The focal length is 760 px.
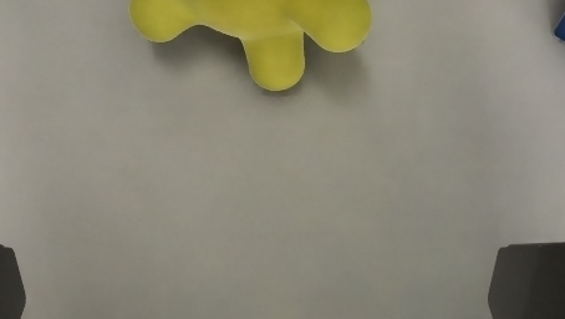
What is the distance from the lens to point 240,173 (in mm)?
204

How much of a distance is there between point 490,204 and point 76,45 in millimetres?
123

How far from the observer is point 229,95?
212mm

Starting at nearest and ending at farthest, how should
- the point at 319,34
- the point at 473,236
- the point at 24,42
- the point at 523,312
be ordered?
the point at 523,312, the point at 319,34, the point at 473,236, the point at 24,42

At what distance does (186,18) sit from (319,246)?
0.07 meters

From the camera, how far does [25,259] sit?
0.20 meters

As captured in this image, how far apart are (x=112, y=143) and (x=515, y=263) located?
0.421 ft

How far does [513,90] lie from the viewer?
0.21m

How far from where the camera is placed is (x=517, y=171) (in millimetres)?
201

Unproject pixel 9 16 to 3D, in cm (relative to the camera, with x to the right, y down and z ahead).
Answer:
(-8.0, -4.2, 22.2)

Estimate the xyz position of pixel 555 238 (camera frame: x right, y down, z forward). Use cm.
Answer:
(6.9, 2.0, 19.5)

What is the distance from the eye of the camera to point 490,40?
0.21 metres

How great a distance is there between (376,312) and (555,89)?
78 millimetres

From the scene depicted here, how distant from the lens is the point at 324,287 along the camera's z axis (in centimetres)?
19.3

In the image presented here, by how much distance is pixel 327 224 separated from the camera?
19.8 centimetres

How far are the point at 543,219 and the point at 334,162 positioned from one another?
0.06 meters

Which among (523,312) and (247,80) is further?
(247,80)

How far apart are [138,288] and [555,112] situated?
0.393 ft

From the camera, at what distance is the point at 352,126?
20.7cm

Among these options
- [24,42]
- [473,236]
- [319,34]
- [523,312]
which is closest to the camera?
[523,312]

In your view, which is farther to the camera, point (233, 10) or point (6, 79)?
point (6, 79)

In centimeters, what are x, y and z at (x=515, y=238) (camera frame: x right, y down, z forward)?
(6.0, 2.0, 19.5)
